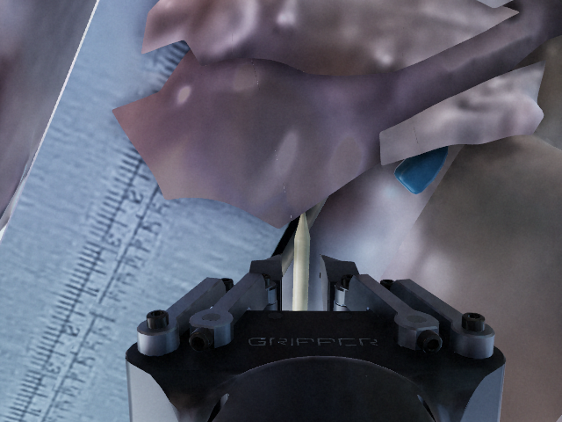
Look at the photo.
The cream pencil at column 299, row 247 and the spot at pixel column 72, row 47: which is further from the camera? spot at pixel column 72, row 47
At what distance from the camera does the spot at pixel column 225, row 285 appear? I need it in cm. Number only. 15.9
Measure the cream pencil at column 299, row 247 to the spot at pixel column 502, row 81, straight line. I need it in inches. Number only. 4.6
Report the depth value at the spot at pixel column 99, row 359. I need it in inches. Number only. 9.5
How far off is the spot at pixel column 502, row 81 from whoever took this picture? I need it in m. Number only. 0.209
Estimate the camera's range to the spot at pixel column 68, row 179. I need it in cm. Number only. 21.1
